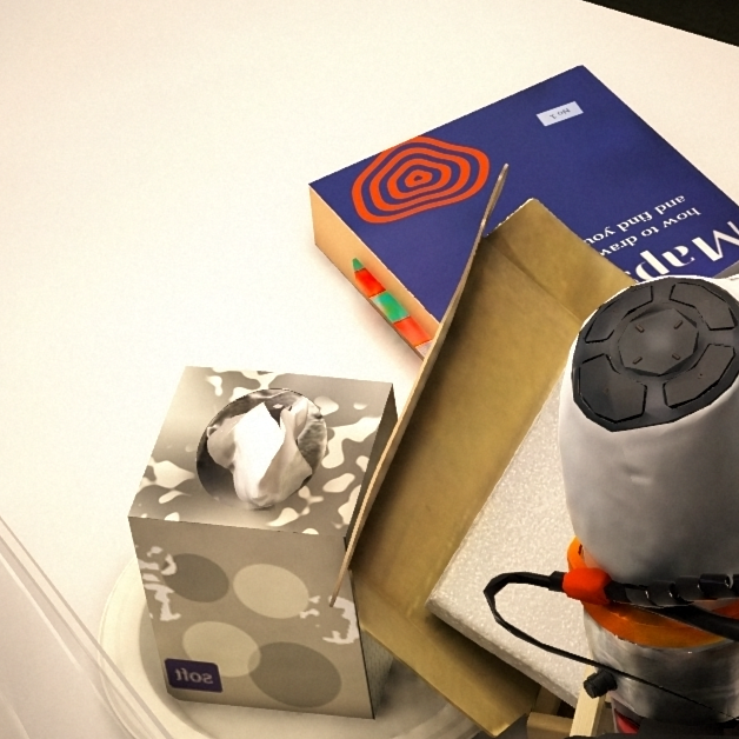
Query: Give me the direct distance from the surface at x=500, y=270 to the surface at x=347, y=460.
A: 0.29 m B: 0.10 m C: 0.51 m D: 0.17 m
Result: D
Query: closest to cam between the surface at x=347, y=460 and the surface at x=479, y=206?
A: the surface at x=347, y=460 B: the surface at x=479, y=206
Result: A
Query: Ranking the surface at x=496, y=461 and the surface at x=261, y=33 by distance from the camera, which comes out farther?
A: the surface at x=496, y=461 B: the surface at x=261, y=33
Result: B
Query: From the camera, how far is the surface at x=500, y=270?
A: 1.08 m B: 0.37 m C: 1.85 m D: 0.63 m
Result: C
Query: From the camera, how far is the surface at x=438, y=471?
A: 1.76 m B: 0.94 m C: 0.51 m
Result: A
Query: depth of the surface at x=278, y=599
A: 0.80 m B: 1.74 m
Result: B
